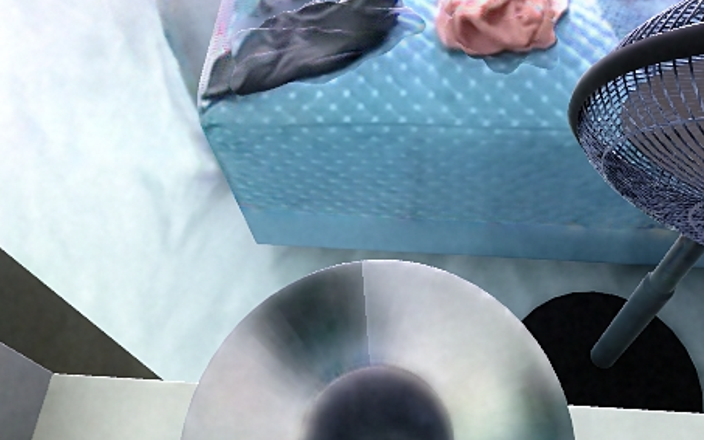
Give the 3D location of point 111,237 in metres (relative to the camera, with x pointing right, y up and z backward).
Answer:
(-0.552, -0.036, -1.681)

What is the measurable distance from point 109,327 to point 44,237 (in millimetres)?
292

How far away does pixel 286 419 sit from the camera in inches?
4.20

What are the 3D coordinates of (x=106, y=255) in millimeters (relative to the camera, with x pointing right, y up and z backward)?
(-555, -78, -1660)

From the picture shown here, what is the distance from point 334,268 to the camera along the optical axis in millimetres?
117

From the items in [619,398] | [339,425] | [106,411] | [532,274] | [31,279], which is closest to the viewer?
[339,425]

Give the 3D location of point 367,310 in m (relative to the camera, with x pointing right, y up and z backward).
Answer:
(0.003, -0.014, -0.113)

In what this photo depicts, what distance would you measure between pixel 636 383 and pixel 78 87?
1.528 m

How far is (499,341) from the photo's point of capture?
0.109 m

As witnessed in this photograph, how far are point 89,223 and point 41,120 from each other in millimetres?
350

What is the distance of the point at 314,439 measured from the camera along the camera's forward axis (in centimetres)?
11.9

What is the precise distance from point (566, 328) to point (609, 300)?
0.395 feet

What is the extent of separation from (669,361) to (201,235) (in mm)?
1047

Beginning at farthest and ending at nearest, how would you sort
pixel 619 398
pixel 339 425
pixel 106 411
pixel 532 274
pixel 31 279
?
pixel 532 274
pixel 619 398
pixel 31 279
pixel 106 411
pixel 339 425

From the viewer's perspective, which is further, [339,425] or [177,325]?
[177,325]

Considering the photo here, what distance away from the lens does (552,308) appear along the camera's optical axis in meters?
1.482

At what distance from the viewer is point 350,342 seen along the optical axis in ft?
0.364

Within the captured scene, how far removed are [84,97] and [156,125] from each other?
0.732 ft

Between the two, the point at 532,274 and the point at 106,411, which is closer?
the point at 106,411

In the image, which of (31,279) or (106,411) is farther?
(31,279)

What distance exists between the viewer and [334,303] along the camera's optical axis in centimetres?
11.4

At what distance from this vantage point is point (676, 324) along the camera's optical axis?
147.4 cm

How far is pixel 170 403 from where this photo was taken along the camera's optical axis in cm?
17.9
